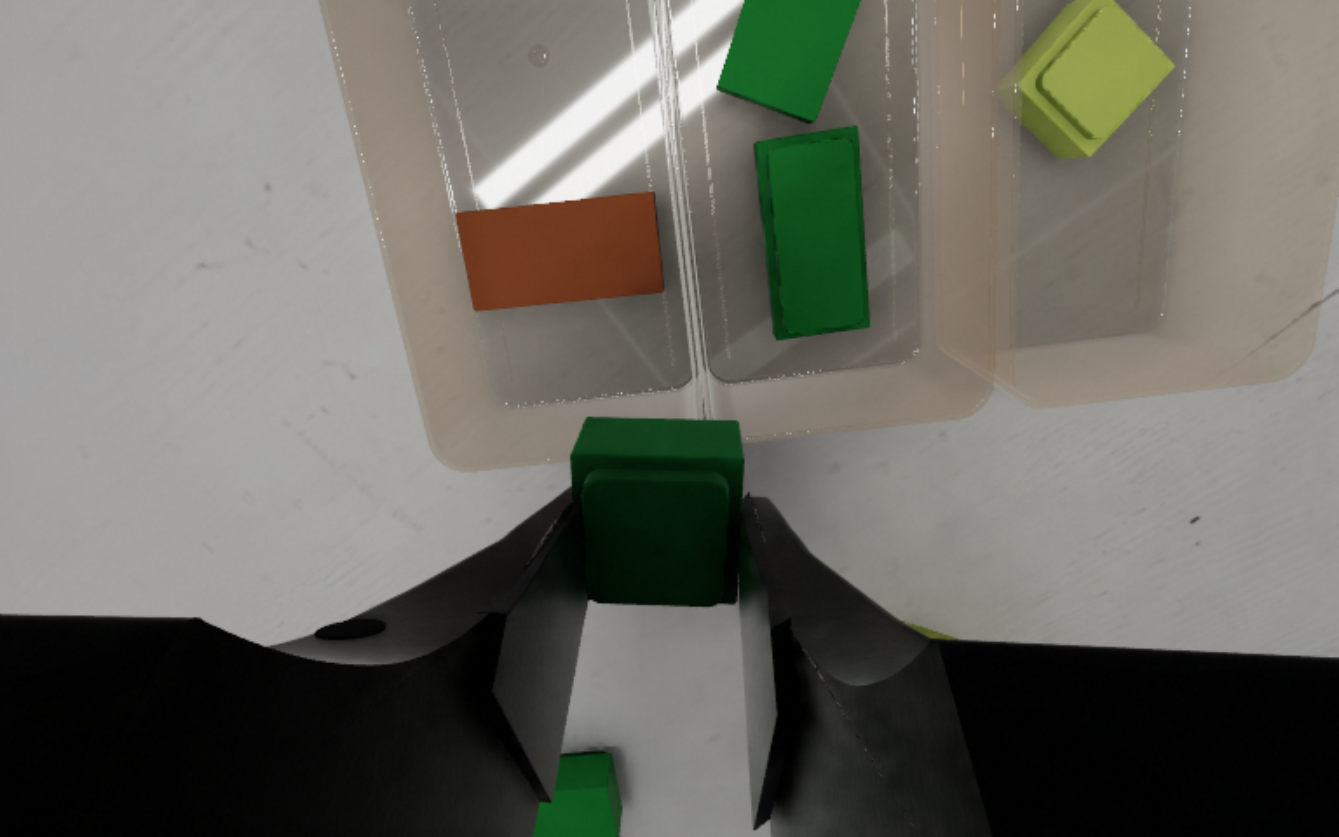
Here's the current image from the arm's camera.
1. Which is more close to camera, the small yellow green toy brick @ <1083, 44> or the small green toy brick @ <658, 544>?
small green toy brick
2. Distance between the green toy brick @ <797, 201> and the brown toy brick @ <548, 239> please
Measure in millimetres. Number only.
80
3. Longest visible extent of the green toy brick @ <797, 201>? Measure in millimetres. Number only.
62
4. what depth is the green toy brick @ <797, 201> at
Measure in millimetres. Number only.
222
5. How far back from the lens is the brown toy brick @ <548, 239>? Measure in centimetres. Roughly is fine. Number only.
23
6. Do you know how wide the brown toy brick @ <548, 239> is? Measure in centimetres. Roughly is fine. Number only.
3
